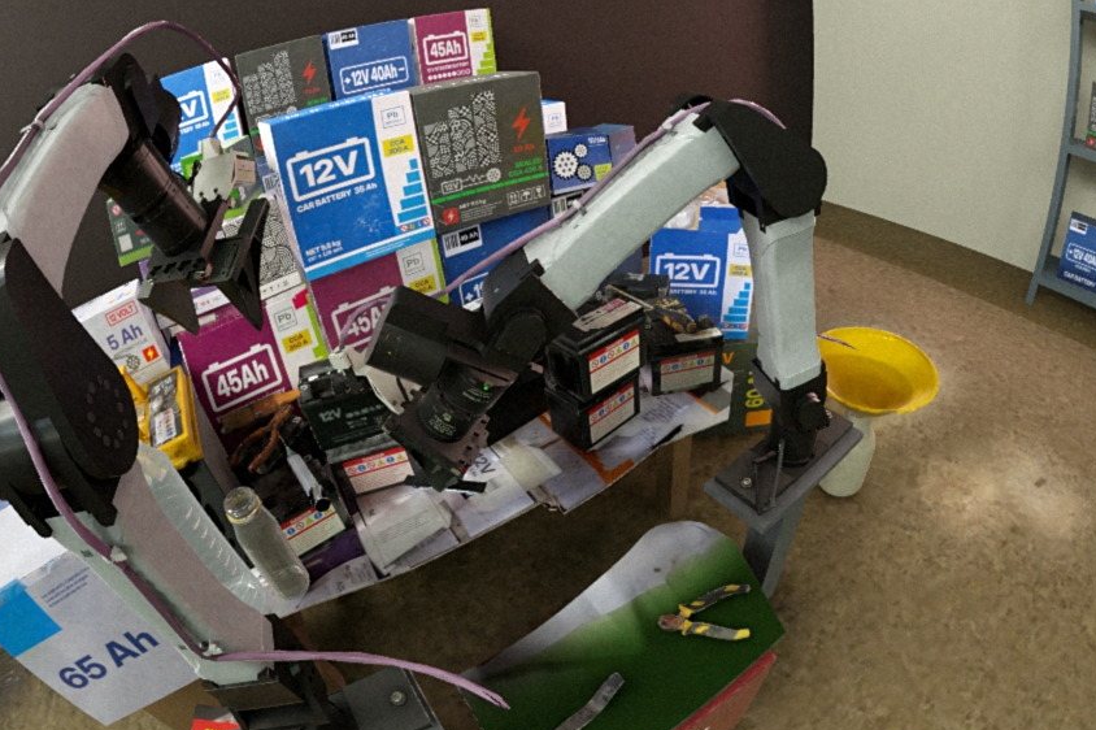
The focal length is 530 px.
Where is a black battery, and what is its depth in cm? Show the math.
Location: (590, 370)
Edges: (550, 374), (646, 315)
Span in pixels = sqrt((646 - 550)^2 + (374 - 315)^2) = 113 px
Physical span: about 14.3 cm
Distance from the camera = focal length * physical span / span in pixels = 530 * 14.3 / 113 = 67.1 cm
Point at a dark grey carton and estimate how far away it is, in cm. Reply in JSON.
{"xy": [472, 114], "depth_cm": 73.2}
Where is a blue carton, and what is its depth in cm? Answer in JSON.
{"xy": [364, 178], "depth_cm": 68.3}
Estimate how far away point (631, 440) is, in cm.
70.4
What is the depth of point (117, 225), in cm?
51.3
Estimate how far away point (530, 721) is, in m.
0.431
